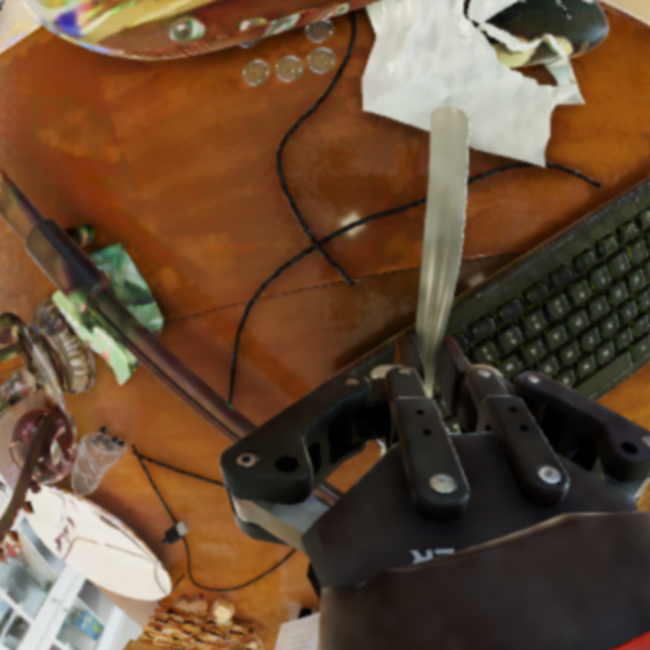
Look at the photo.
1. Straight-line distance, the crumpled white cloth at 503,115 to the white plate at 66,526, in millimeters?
615 mm
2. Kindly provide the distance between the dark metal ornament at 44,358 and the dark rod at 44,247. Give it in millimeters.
95 mm
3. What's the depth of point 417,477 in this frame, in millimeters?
70 mm
